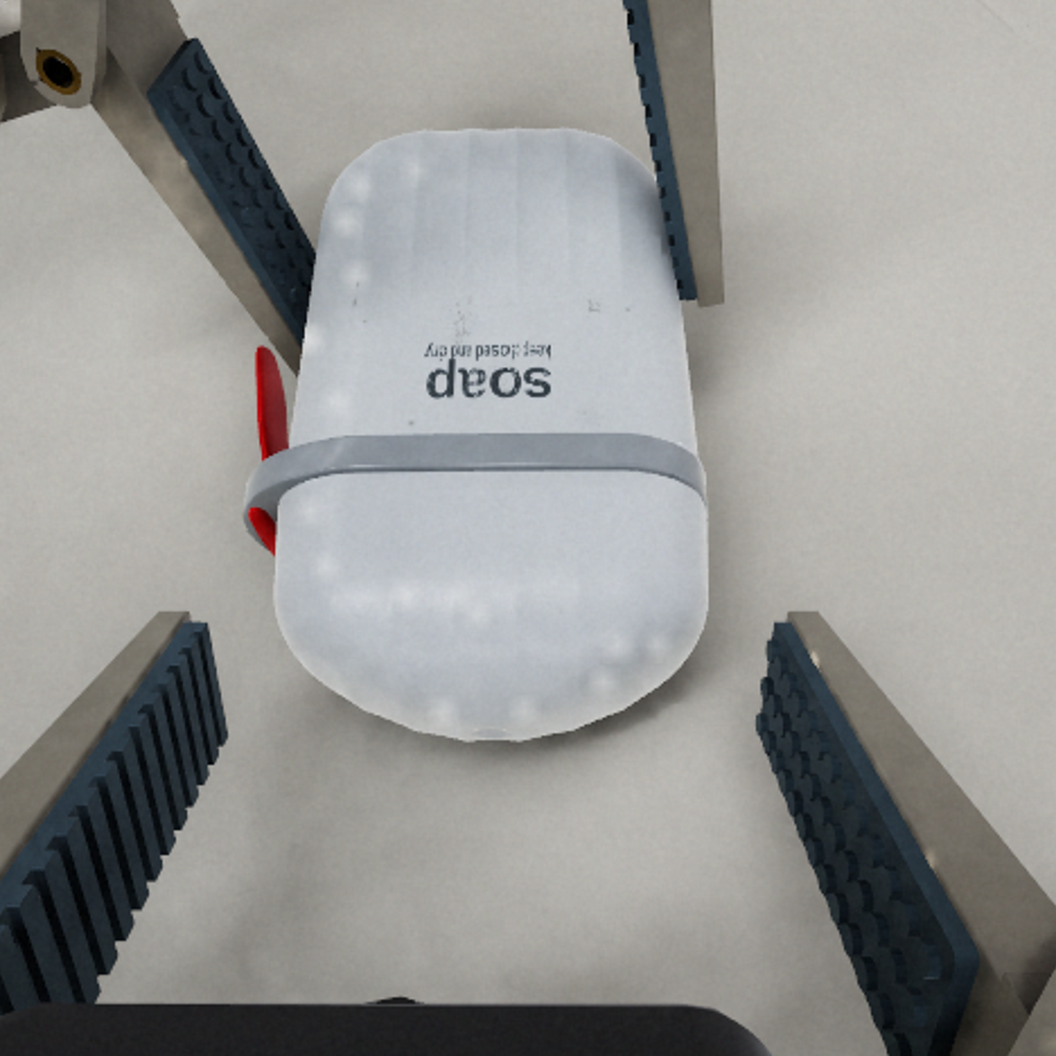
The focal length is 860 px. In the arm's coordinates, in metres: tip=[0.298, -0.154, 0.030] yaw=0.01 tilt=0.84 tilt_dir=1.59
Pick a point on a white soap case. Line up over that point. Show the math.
White soap case: pixel (429, 269)
Going straight down, the gripper lands at: (495, 660)
Error right in the picture ~ -0.010 m
Error up in the picture ~ 0.054 m
Picture right, in the arm's axes = (cos(yaw), sin(yaw)) = (cos(0.01), sin(0.01)) = (1.000, 0.010)
Picture up, in the arm's axes = (-sin(yaw), cos(yaw)) = (-0.010, 1.000)
Move = error right * picture right + error up * picture up = -0.010 * (1.000, 0.010) + 0.054 * (-0.010, 1.000) = (-0.011, 0.054) m
Target = tip + move = (0.298, -0.154) + (-0.011, 0.054) = (0.287, -0.100) m
Length of the move = sqrt((-0.011)**2 + 0.054**2) = 0.055 m
Already lined up (within 0.02 m)? 0.055 >= 0.02, so no
